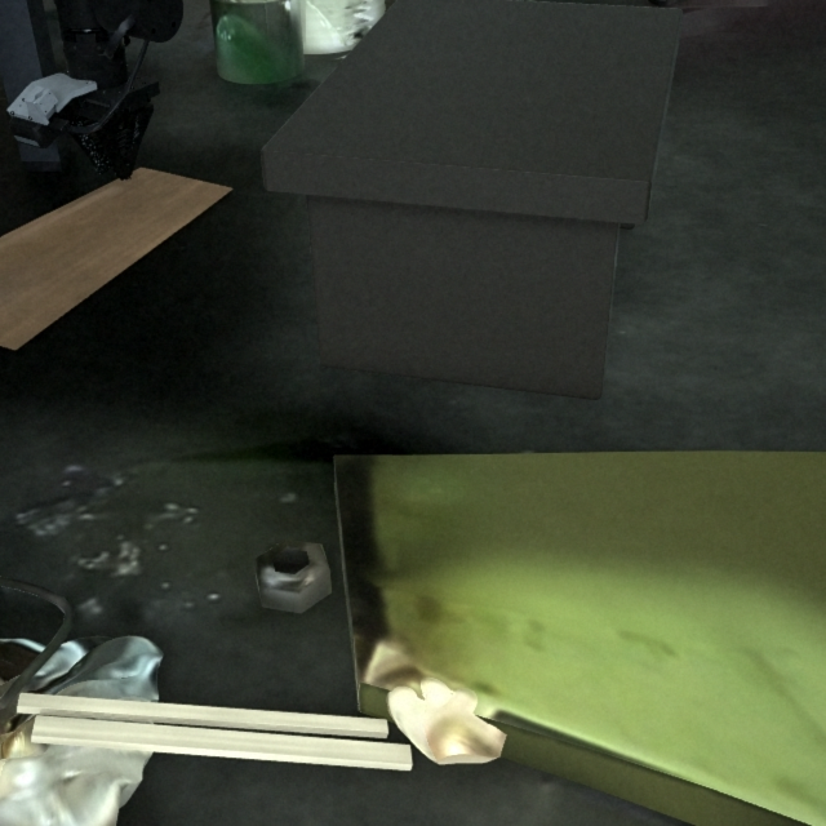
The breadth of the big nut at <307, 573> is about 0.043 m.
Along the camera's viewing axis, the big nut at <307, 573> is 0.663 m out.
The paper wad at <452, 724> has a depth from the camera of 0.564 m.
